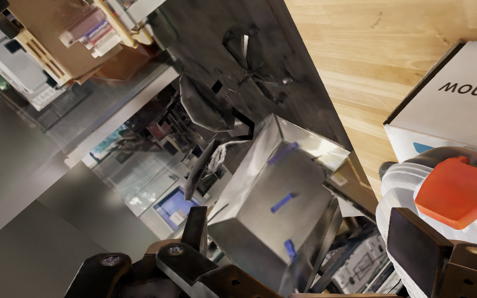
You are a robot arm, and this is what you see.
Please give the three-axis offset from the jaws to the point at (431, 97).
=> Looks like 13.3 cm to the right, 4.6 cm up and 12.6 cm forward.
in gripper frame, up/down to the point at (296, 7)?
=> 14.4 cm up relative to the gripper axis.
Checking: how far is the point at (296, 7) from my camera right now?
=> 46.5 cm, roughly.
